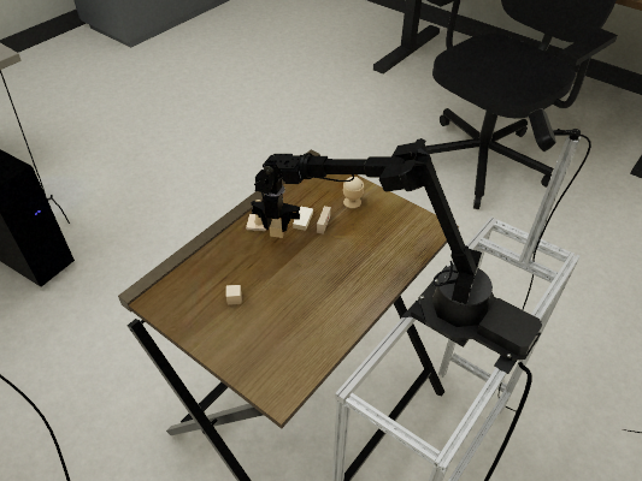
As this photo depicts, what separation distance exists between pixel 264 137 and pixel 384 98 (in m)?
0.691

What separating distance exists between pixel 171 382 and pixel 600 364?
56.07 inches

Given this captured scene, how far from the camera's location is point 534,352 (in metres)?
1.937

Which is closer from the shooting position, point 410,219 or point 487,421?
point 410,219

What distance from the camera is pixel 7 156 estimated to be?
1883 millimetres

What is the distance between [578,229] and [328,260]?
1.500 meters

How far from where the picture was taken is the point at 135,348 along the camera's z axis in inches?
76.27

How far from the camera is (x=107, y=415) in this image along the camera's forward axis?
1.771m

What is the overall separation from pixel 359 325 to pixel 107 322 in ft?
3.926

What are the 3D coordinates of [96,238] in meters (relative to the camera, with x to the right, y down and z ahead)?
(-0.882, -0.007, 2.282)

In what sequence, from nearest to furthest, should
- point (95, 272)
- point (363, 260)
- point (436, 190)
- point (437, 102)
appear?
1. point (436, 190)
2. point (363, 260)
3. point (95, 272)
4. point (437, 102)

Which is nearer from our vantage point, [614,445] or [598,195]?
[614,445]

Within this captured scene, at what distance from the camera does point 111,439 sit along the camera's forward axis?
1.719 m

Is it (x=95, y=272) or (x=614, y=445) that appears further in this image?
(x=95, y=272)

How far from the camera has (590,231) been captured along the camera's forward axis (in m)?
2.333

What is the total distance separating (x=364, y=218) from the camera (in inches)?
52.93

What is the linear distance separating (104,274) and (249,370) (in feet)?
4.224

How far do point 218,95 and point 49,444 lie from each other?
6.169 ft

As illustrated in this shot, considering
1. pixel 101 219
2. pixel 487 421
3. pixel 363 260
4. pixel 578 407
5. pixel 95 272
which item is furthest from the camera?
pixel 101 219

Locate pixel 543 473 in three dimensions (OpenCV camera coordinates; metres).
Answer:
(0.640, 0.669, 1.660)

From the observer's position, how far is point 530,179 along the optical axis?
2.551 m

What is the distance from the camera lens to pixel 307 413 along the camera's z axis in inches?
70.15

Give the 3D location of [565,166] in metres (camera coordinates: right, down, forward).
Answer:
(0.450, -0.136, 1.065)
